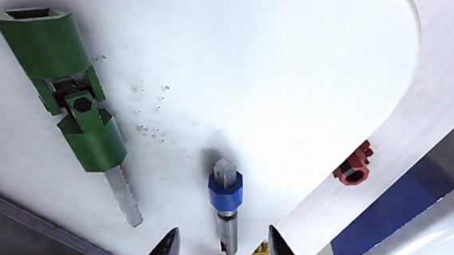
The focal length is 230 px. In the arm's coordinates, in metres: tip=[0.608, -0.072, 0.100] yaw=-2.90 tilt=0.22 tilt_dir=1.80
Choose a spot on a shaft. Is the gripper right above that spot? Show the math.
Shaft: at (230, 186)
Where the gripper would land: (227, 181)
Gap right in the picture ≈ 0.002 m
Gap up in the picture ≈ -0.006 m
Picture right, in the arm's axes = (cos(yaw), sin(yaw)) = (cos(-2.90), sin(-2.90)) = (-0.971, -0.239)
Picture up, in the arm's axes = (-sin(yaw), cos(yaw)) = (0.239, -0.971)
Move = gap right * picture right + gap up * picture up = 0.002 * (-0.971, -0.239) + (-0.006) * (0.239, -0.971) = (-0.003, 0.005) m
Target = tip + move = (0.608, -0.072) + (-0.003, 0.005) = (0.605, -0.067) m
Distance to move = sqrt((-0.003)^2 + 0.005^2) = 0.006 m
Lined up (within 0.02 m)? 0.006 < 0.02, so yes
